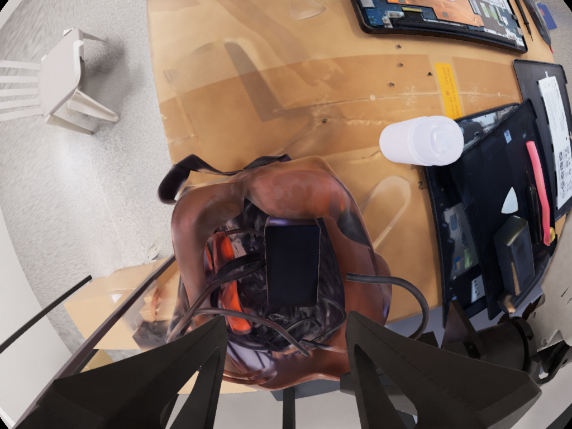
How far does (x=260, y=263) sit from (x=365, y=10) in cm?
26.7

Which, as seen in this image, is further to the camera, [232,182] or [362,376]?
[232,182]

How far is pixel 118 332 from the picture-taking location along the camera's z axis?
109.4cm

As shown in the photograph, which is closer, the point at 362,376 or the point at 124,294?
the point at 362,376

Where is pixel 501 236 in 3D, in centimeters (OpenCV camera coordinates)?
(27.2, 2.8, 21.9)

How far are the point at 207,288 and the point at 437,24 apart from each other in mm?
348

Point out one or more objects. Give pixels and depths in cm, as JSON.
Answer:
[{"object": "white laptop battery", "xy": [559, 196], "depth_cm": 22.6}, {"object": "pink cleaning brush", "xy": [549, 233], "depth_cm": 21.8}, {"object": "black charger brick", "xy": [300, 267], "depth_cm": 15.3}, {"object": "white plastic chair", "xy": [66, 64], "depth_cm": 73.8}]

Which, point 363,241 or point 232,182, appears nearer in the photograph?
point 363,241

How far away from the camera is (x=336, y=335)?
26.8 centimetres

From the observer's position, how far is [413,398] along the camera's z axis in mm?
38

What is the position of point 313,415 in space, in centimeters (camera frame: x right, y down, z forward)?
(20.4, 151.4, 137.3)

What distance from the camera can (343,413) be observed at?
1312mm

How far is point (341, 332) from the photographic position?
0.26 meters

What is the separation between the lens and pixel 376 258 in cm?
14.3

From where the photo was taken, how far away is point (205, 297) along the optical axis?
0.14m

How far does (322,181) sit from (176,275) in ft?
4.14

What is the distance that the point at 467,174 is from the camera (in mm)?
216

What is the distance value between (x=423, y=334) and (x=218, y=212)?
19.1cm
